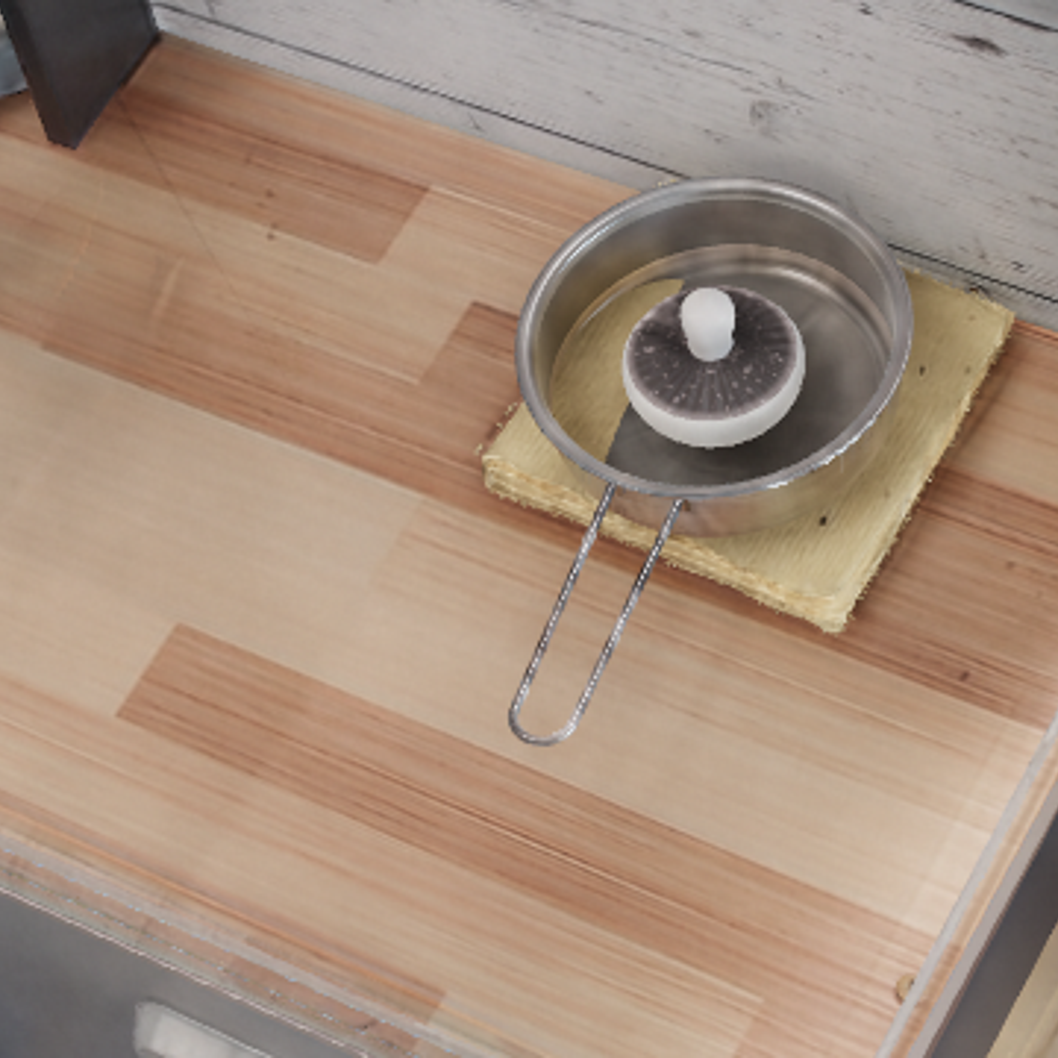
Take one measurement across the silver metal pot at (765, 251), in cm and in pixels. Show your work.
Actual size ≈ 8.4 cm
Edges: (526, 294), (741, 534)
Size in pixels = √((741 - 526)² + (534 - 294)²) = 322 px
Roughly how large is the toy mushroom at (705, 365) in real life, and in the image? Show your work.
Actual size ≈ 4.5 cm
Edges: (623, 365), (805, 365)
Size in pixels = 805 - 623 = 182 px
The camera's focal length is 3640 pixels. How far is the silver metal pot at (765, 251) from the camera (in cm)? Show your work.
Depth = focal length × actual size / size in pixels = 3640 × 8.4 / 322 = 95.0 cm
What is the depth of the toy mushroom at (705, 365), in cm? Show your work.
Depth = focal length × actual size / size in pixels = 3640 × 4.5 / 182 = 90.0 cm
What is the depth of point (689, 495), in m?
0.883
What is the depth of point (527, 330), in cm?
92.1
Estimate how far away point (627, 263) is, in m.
0.949
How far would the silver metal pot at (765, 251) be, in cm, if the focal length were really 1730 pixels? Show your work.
Depth = focal length × actual size / size in pixels = 1730 × 8.4 / 322 = 45.1 cm
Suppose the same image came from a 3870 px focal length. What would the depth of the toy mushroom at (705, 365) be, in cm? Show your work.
Depth = focal length × actual size / size in pixels = 3870 × 4.5 / 182 = 95.7 cm
